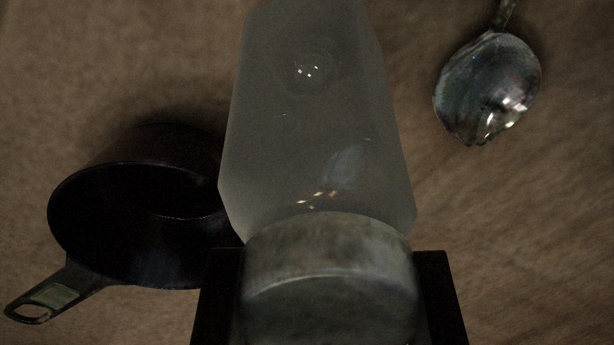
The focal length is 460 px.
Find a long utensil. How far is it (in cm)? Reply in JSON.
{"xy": [476, 81], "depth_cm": 18.1}
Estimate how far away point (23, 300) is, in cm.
23.7
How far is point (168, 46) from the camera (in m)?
0.17
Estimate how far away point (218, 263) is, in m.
0.10
